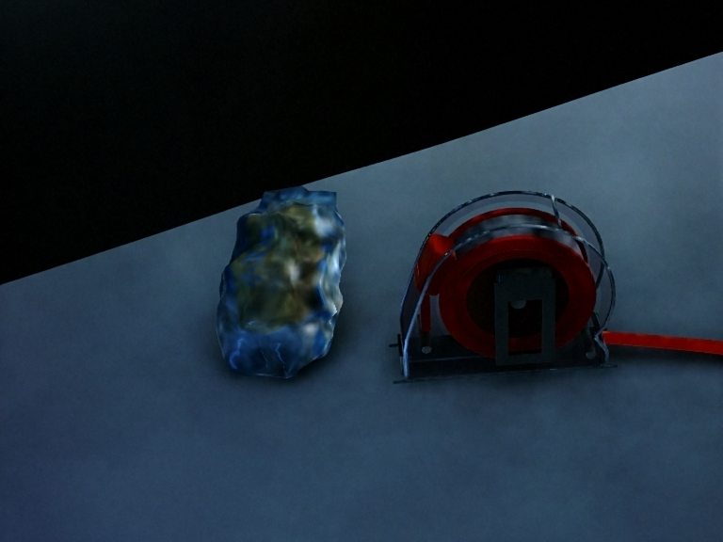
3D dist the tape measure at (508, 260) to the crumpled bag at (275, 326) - 8.5 centimetres
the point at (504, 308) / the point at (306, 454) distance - 8.2 centimetres
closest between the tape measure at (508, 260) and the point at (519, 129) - the tape measure at (508, 260)
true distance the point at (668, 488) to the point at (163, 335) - 19.8 centimetres
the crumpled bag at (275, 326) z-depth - 62.3 centimetres
